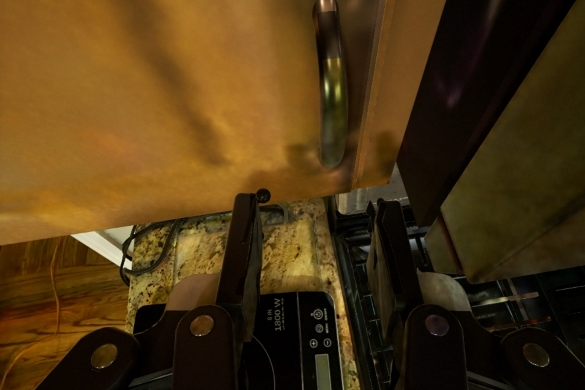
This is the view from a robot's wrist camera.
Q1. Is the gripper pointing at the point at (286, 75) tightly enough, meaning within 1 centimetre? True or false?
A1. false

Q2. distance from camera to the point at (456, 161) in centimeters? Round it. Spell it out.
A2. seventeen centimetres

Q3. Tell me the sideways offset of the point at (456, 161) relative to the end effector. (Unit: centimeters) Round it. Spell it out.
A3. seven centimetres to the right

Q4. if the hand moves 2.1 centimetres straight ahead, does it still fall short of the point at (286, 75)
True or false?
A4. true

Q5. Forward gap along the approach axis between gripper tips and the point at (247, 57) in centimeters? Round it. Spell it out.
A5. five centimetres

